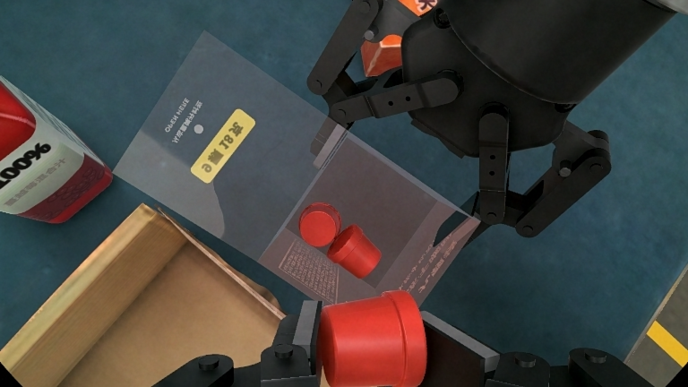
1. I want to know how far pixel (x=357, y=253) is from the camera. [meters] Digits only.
0.315
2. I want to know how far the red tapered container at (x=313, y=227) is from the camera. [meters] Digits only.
0.314
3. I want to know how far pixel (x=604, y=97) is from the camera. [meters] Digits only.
0.464
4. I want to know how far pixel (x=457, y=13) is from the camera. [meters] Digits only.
0.183
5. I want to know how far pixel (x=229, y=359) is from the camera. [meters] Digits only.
0.122
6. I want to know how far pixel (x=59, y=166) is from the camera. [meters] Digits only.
0.289
